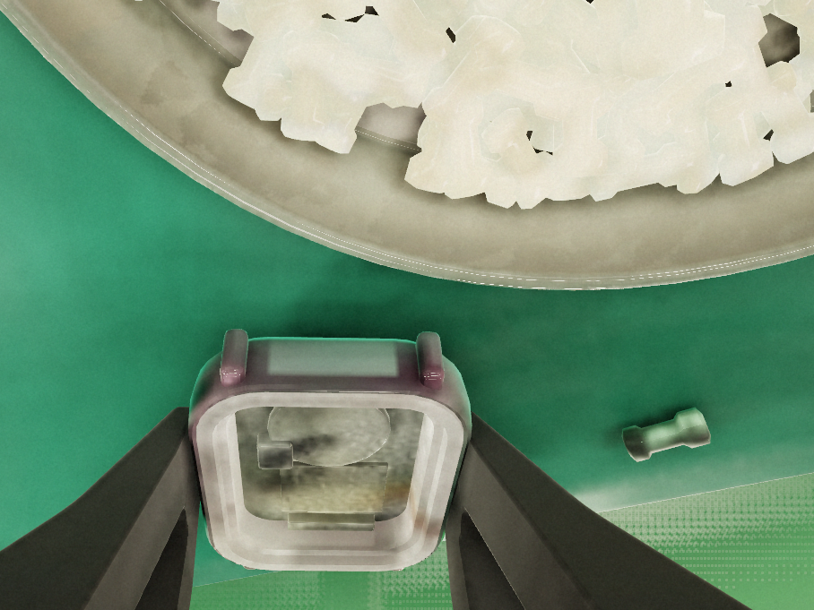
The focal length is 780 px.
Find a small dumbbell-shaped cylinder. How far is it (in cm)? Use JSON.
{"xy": [673, 431], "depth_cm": 12.4}
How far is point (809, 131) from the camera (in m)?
0.08
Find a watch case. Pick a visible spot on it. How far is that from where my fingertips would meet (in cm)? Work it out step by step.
Where the fingertips would meet: at (323, 440), depth ≈ 11.6 cm
Watch case: at (292, 481), depth ≈ 11.4 cm
Ahead = object depth − fingertip depth = 11.4 − 11.6 = -0.2 cm
Right of the fingertips ≈ -0.4 cm
Down from the fingertips ≈ 0.6 cm
Total distance = √(ahead² + right² + down²) = √((-0.2)² + (-0.4)² + 0.6²) = 0.7 cm
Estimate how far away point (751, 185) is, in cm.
8.2
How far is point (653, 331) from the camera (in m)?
0.11
